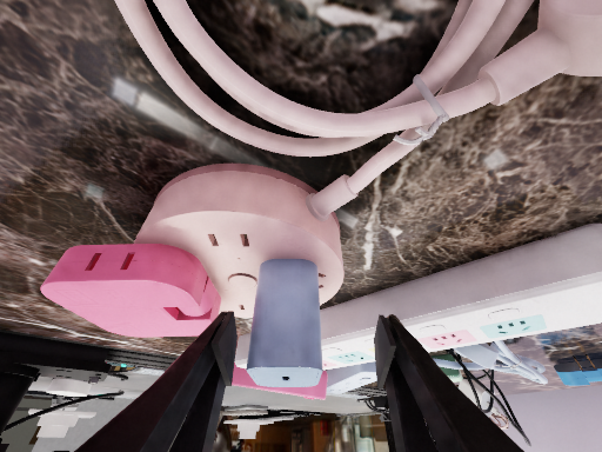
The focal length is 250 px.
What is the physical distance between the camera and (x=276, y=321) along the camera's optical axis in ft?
0.299

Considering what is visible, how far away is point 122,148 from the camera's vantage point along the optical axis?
102 mm

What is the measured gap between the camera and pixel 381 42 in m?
0.074

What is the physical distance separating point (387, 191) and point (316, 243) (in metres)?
0.045

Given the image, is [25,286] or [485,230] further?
[25,286]

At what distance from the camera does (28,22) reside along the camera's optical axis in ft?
0.234

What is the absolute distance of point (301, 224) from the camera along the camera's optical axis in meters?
0.095

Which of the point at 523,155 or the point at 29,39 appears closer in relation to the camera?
the point at 29,39

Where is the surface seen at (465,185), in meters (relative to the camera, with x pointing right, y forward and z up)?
(0.076, 0.115, 0.019)

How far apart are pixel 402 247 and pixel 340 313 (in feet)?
0.272

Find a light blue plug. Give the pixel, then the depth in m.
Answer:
(273, 341), 0.087 m

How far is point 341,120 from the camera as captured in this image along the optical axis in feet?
0.245

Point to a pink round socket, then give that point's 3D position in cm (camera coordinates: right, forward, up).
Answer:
(286, 225), at (-0.5, 9.3, 0.0)

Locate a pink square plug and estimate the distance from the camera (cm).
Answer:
(116, 299), 10.1 cm

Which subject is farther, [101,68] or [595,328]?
[595,328]

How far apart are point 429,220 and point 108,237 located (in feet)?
0.597

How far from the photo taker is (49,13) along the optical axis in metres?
0.070

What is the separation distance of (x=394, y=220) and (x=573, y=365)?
44.6 centimetres

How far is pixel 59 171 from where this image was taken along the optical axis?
0.111 metres

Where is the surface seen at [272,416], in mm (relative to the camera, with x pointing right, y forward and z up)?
(-116, 1002, -762)
